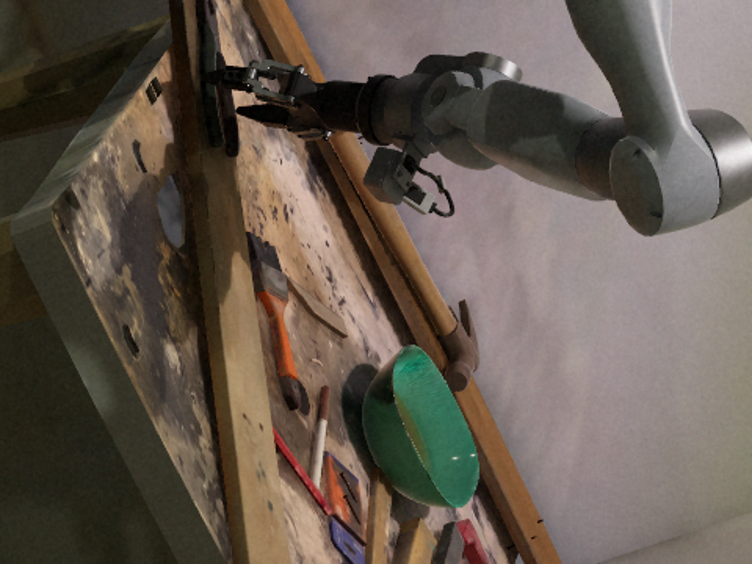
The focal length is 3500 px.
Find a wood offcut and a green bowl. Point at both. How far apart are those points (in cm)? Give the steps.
Wood offcut: at (412, 538), depth ≈ 357.0 cm
Green bowl: at (417, 461), depth ≈ 355.6 cm
Difference in the image plane ≈ 7.9 cm
Depth difference = 357.0 − 355.6 = 1.4 cm
Total distance = √(difference in the image plane² + depth difference²) = √(7.9² + 1.4²) = 8.0 cm
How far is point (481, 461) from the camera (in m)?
3.81
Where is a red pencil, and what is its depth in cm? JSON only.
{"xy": [309, 481], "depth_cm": 341.2}
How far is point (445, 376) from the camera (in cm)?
375.8
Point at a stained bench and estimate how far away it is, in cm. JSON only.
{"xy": [16, 251], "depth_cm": 310.4}
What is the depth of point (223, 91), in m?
3.48
